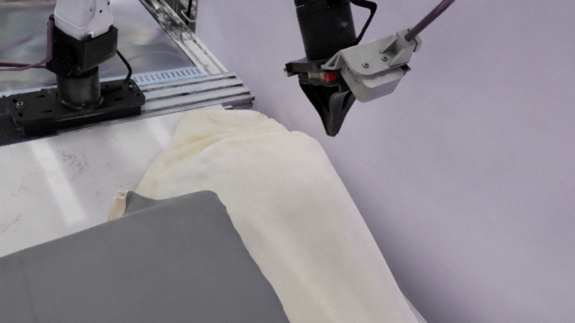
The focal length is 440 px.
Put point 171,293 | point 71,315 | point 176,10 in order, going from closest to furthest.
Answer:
1. point 71,315
2. point 171,293
3. point 176,10

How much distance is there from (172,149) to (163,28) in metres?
0.44

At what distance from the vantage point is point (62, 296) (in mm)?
287

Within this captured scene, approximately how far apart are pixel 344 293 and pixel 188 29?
0.77m

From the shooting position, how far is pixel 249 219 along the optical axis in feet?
1.77

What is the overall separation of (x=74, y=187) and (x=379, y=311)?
0.45m

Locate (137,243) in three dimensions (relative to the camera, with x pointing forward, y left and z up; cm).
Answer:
(33.7, 11.4, -6.2)

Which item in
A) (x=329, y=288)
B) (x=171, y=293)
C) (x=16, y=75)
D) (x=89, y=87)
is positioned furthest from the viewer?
(x=16, y=75)

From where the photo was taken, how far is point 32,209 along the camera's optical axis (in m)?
0.59

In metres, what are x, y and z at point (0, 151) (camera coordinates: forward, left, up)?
(0.648, 0.420, 0.015)

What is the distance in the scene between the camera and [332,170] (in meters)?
0.63

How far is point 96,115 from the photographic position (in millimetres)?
730

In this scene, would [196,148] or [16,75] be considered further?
[16,75]

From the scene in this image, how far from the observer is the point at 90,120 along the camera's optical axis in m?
0.73

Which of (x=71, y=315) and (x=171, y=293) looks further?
(x=171, y=293)

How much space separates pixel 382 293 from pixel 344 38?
0.29m

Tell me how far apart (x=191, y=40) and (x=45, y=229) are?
573 mm

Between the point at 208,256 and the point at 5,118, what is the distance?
0.53 m

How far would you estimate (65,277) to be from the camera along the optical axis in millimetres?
301

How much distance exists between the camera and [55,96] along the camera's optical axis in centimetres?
71.8

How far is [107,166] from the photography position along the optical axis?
67.4 cm

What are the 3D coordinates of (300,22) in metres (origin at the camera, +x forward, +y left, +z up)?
(0.461, -0.014, 0.144)

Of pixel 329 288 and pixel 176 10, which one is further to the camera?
pixel 176 10
